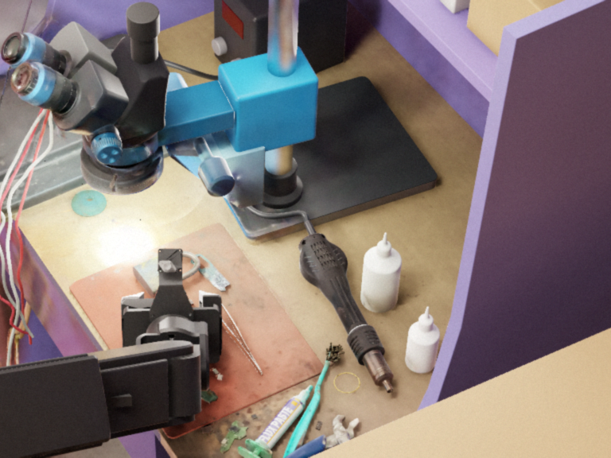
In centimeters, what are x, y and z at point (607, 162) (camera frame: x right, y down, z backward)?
(26.8, -5.9, -150.7)

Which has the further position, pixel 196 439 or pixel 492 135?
pixel 196 439

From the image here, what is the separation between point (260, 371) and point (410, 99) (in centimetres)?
48.3

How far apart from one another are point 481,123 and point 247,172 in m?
0.344

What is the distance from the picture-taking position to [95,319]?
1.892m

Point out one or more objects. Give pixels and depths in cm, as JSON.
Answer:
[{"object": "teal toothbrush", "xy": [294, 442], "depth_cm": 178.1}, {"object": "black hot air gun", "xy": [331, 271], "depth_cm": 191.0}, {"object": "flux paste syringe", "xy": [286, 415], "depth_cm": 179.4}, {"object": "small green circuit board", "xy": [238, 433], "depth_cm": 179.5}, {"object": "stereo microscope", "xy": [318, 153], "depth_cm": 206.0}, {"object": "white bottle", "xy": [384, 278], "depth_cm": 186.9}]

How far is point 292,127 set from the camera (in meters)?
1.898

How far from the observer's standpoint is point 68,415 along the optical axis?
151.3 cm

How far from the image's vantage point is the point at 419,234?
6.558 feet

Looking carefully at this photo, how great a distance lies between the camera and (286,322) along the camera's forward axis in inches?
74.75

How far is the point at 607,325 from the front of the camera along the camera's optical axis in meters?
1.729

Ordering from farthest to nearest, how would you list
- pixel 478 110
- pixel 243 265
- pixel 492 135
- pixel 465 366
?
pixel 478 110
pixel 243 265
pixel 465 366
pixel 492 135

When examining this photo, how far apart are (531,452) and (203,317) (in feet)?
1.708

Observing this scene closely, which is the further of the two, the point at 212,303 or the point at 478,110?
the point at 478,110

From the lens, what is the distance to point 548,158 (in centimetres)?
144.6

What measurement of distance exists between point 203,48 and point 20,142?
304 mm

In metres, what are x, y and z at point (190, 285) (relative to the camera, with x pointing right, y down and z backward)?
(-0.131, 0.065, -1.930)

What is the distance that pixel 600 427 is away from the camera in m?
1.409
